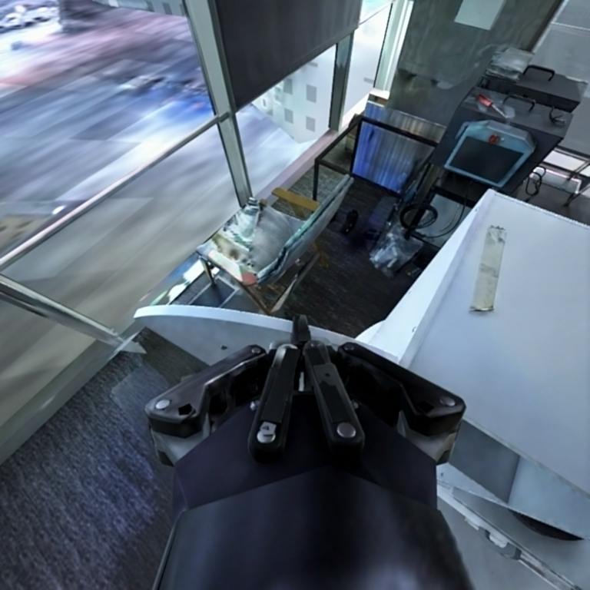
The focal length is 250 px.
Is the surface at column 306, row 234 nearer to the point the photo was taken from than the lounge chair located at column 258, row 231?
Yes.
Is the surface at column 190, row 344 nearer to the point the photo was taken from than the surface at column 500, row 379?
No.
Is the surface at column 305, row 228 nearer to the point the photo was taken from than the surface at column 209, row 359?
No.
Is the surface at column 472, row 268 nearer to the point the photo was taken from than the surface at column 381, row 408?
No.
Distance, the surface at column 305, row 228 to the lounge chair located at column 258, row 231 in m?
About 0.779 m.
